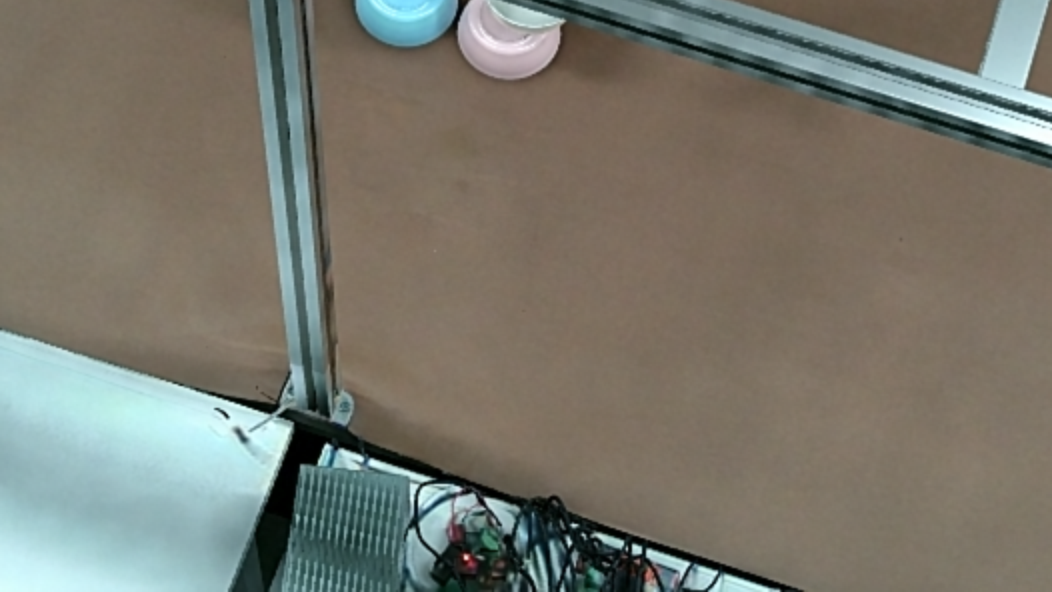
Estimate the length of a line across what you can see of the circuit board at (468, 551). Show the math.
Real size ≈ 6.0 cm
Opposite edges: (444, 551), (499, 551)
Apparent size = 499 - 444 = 55 px
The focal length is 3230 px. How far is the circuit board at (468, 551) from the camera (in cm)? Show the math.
Distance from the camera = focal length * real size / apparent size = 3230 * 6.0 / 55 = 352.4 cm
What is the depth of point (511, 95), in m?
3.72
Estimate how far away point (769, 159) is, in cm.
370.1
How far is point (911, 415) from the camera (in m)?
3.57
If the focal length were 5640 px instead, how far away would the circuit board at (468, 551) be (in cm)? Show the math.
Distance from the camera = focal length * real size / apparent size = 5640 * 6.0 / 55 = 615.3 cm
